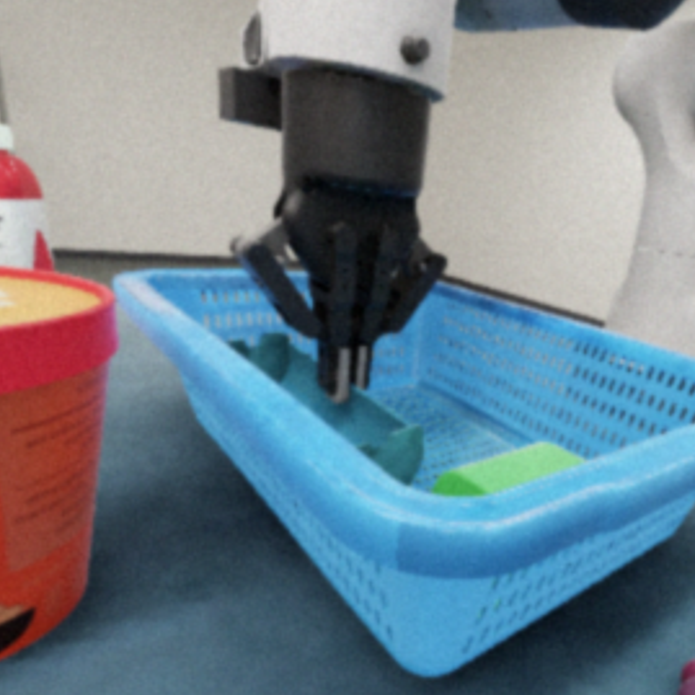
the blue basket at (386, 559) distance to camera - 12.2 cm
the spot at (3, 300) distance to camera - 22.0 cm
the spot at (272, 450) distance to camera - 16.1 cm
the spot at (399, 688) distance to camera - 18.1 cm
